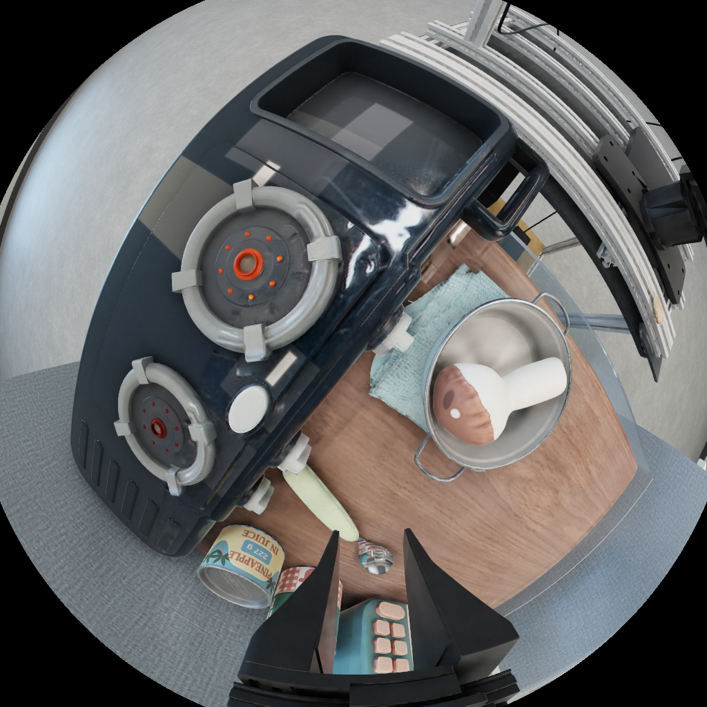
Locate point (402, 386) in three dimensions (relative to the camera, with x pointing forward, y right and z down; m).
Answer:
(0.159, 0.030, 0.020)

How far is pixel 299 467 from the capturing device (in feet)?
0.45

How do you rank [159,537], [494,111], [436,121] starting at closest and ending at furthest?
1. [494,111]
2. [436,121]
3. [159,537]

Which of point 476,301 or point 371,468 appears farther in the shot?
point 371,468

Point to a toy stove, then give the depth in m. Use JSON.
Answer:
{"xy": [259, 235], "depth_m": 0.108}

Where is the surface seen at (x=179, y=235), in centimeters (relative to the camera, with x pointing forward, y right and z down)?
(11.1, -9.4, -6.4)

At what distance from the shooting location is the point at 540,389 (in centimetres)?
11.5

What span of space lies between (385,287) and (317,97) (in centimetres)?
16.2

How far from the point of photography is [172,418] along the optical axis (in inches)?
4.83

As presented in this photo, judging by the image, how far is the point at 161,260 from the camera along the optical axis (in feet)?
0.37

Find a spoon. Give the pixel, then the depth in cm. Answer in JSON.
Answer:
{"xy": [328, 512], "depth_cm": 16.7}

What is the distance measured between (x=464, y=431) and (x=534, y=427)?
0.07 metres

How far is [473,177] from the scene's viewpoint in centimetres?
10.6

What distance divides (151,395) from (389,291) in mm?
145

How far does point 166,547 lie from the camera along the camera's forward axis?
149 mm

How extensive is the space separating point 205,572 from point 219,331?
0.686ft

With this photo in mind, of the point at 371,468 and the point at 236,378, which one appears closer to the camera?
the point at 236,378

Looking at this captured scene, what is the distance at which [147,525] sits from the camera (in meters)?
0.15

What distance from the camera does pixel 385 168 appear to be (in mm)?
133
